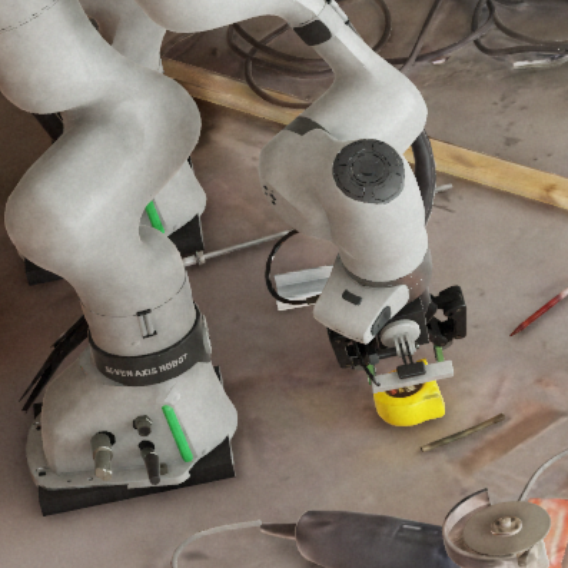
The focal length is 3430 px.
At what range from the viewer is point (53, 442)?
3.549 metres

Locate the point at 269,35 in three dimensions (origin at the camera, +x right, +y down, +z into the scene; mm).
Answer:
(-18, -307, 4223)

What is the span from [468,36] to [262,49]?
258 mm

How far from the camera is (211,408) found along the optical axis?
3556 millimetres

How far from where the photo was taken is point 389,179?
322.7 cm

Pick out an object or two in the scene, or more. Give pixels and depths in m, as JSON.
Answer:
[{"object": "dark grey angle grinder", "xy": [356, 545], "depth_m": 3.346}, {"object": "coiled black cable", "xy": [544, 45], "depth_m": 4.087}]

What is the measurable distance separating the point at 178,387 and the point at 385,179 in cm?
40.7

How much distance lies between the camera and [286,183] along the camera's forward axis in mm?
3290

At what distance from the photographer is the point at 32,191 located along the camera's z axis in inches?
131.01

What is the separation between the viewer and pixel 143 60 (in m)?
3.786

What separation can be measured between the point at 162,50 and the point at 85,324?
684 mm

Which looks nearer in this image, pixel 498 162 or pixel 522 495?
pixel 522 495

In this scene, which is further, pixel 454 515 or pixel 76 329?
pixel 76 329

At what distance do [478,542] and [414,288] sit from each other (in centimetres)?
26.3

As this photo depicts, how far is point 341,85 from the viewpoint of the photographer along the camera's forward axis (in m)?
3.336

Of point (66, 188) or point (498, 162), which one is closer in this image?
point (66, 188)

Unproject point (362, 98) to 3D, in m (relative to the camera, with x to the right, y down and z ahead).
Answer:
(0.076, -0.180, 3.316)

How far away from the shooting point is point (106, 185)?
3346 millimetres
